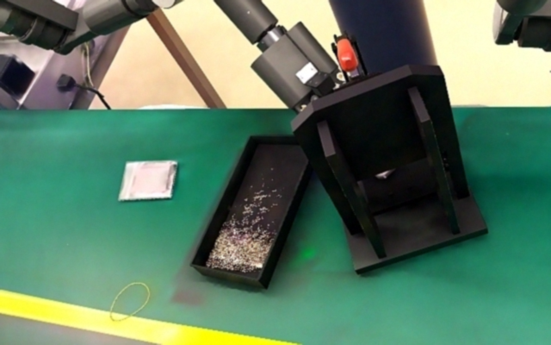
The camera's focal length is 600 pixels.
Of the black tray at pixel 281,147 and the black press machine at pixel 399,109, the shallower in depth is the black press machine.
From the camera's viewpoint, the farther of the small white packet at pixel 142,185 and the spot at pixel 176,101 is the spot at pixel 176,101.
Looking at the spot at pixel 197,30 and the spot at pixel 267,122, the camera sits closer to the spot at pixel 267,122.
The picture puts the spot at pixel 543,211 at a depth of 0.752 m.
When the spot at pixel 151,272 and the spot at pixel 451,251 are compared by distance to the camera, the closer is the spot at pixel 451,251.
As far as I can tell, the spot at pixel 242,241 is 0.888 m from the camera.
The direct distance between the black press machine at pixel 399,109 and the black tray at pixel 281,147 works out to 0.356 m.
